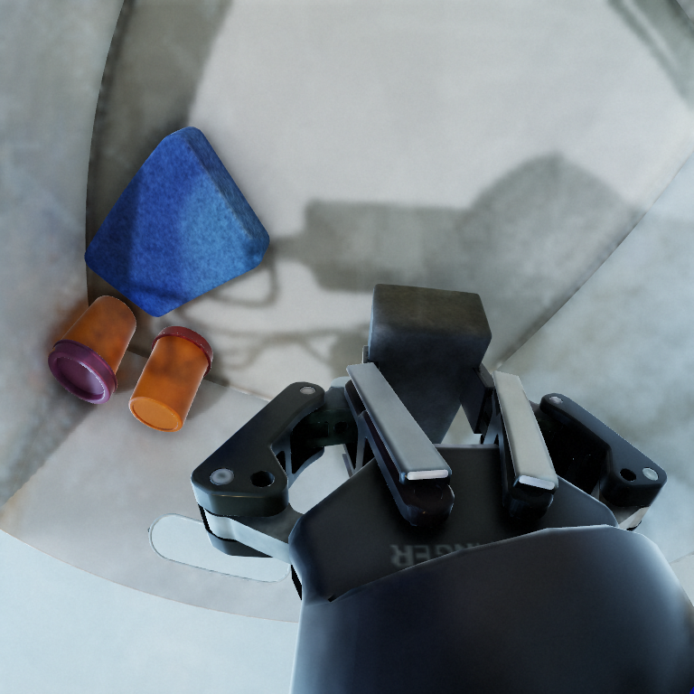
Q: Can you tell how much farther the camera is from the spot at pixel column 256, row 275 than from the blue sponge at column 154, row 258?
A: 0.032 metres
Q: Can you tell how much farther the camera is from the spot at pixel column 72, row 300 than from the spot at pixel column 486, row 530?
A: 0.104 metres
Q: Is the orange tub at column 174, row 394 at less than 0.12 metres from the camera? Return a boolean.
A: false
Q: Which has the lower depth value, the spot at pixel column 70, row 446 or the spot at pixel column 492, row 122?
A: the spot at pixel column 492, row 122
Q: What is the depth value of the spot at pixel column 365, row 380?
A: 0.110 metres
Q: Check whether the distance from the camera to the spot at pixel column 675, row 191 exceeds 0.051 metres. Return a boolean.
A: true
